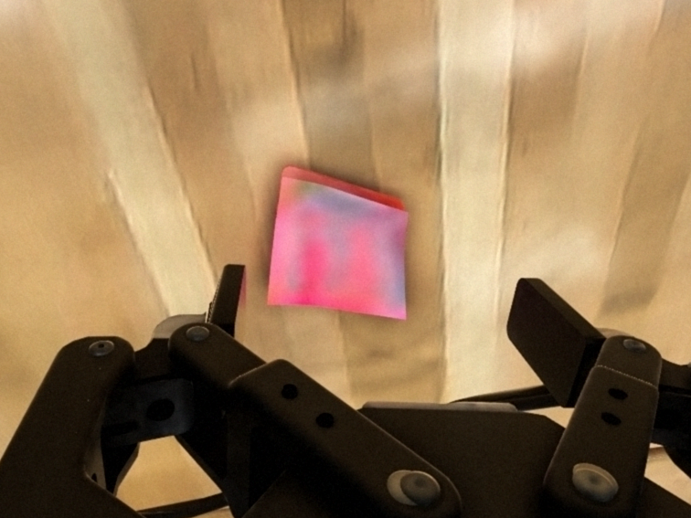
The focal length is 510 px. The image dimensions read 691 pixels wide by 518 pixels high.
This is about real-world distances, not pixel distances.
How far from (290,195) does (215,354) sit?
10.4 cm

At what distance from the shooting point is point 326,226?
0.695 feet

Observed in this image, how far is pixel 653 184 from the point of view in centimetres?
22.3

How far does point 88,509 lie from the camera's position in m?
0.066

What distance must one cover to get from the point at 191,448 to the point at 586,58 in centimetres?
18.5

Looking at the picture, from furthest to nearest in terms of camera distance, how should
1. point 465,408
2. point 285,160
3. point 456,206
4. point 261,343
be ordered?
point 261,343 → point 456,206 → point 285,160 → point 465,408

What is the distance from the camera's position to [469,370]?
281 millimetres

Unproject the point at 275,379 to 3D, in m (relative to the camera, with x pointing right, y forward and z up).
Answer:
(-0.012, 0.089, -0.021)

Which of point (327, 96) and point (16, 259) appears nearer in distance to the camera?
point (327, 96)

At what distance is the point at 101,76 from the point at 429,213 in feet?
0.454

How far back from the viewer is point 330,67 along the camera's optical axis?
180mm

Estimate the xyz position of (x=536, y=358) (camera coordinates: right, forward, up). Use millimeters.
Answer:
(55, 150, -29)

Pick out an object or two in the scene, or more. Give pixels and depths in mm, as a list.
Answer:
- pink sticky notes (316, 265): 222 mm

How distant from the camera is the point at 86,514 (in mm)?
66

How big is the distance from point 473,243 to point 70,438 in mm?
188

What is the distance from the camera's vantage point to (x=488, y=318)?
26.0 cm

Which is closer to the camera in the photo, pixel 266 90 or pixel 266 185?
pixel 266 90

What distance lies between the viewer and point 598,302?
26.0 centimetres
